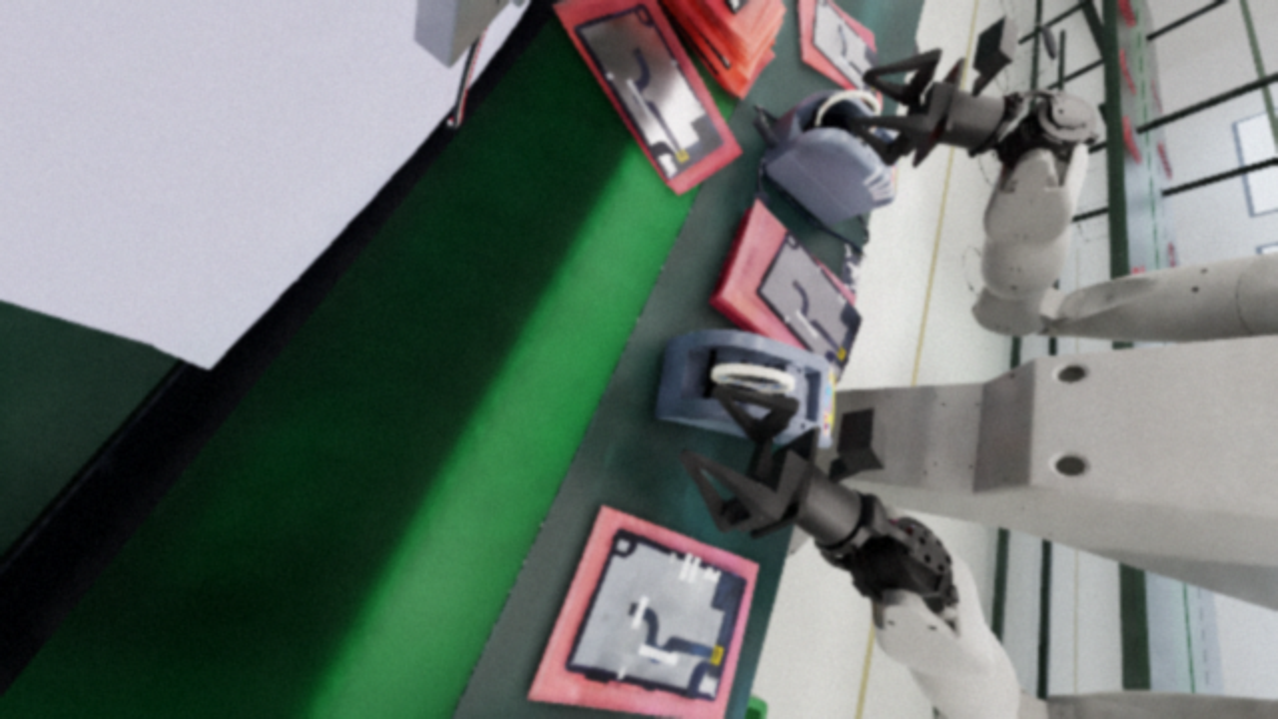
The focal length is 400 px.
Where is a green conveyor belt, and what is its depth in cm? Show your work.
Pixel: (448, 398)
Endpoints: (273, 361), (522, 563)
Apparent span = sqrt((522 - 273)^2 + (563 - 361)^2) = 321 px
True span: about 30.3 cm
Depth = focal length * true span / apparent span = 400 * 30.3 / 321 = 37.8 cm
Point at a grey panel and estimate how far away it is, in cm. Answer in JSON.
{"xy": [799, 292], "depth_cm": 66.4}
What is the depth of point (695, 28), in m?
0.638
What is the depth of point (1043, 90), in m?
0.450
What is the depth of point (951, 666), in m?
0.377
